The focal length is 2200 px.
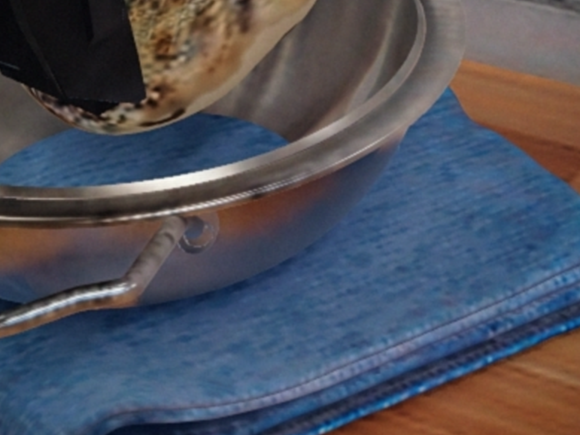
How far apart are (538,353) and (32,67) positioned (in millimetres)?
79

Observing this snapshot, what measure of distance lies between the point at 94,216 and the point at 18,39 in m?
0.033

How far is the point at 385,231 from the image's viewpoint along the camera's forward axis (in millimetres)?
312

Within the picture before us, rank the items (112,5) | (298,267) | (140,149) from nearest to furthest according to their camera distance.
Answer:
(112,5)
(298,267)
(140,149)

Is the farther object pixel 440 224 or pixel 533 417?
pixel 440 224

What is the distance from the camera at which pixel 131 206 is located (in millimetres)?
269

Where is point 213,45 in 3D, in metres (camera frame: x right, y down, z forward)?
(-0.010, -0.023, 0.292)

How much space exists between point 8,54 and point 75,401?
49 millimetres

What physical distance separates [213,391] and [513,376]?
4.4cm

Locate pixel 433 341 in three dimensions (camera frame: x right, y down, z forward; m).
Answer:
(0.019, 0.017, 0.296)

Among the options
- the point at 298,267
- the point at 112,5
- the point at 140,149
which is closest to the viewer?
the point at 112,5

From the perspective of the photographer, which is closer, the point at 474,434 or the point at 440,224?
the point at 474,434

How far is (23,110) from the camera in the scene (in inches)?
13.59

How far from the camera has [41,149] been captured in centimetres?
34.0

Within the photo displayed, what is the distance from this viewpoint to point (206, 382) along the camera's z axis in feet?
0.923

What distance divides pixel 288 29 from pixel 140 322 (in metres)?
0.045

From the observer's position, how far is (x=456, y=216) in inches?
12.40

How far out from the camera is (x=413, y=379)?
0.294m

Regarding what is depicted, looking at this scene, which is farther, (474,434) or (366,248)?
(366,248)

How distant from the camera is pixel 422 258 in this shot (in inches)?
12.07

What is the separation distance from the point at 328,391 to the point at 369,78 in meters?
0.061

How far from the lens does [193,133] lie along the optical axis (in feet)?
1.116

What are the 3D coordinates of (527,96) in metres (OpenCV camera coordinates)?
(0.040, -0.020, 0.367)
